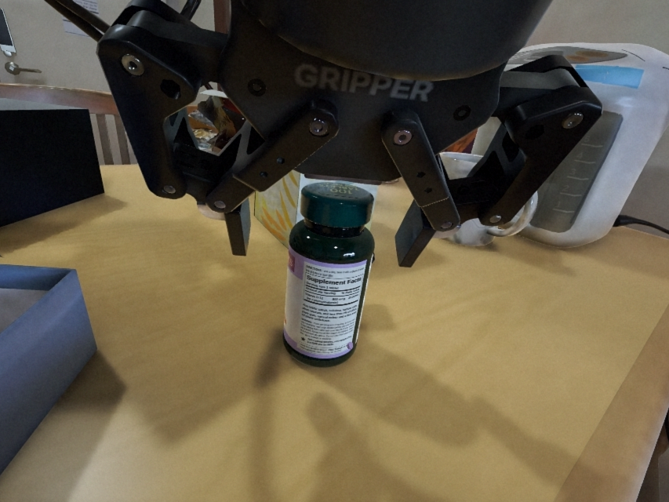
Operator: How far away from the viewer does the bottle at (325, 264) sit?
1: 7.9 centimeters 2: 16.6 centimeters
Robot: 2
Operator: How far away from the viewer does the black box at (11, 176) sit?
1: 31.5 centimeters 2: 16.1 centimeters 3: 8.3 centimeters 4: 4.2 centimeters
Robot: 1
Operator: How far away from the viewer does pixel (366, 100) sit?
1: 9.3 centimeters 2: 18.8 centimeters
Robot: 1
Operator: How far away from the viewer does pixel (577, 292) sit?
1: 16.1 centimeters 2: 11.1 centimeters 3: 33.6 centimeters 4: 23.3 centimeters
Robot: 3
